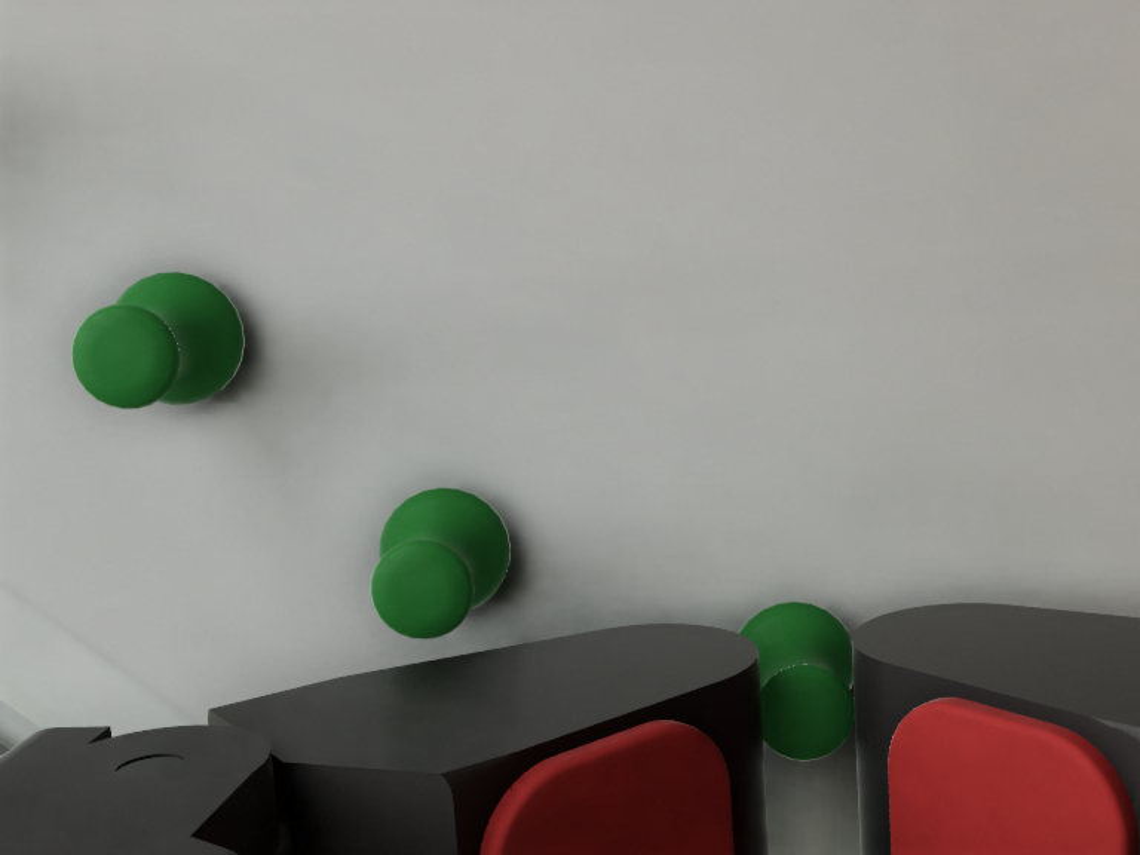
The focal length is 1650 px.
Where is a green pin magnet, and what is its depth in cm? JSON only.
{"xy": [152, 349], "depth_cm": 17.5}
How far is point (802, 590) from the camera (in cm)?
20.4
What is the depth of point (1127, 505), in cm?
20.4
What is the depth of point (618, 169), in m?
0.195
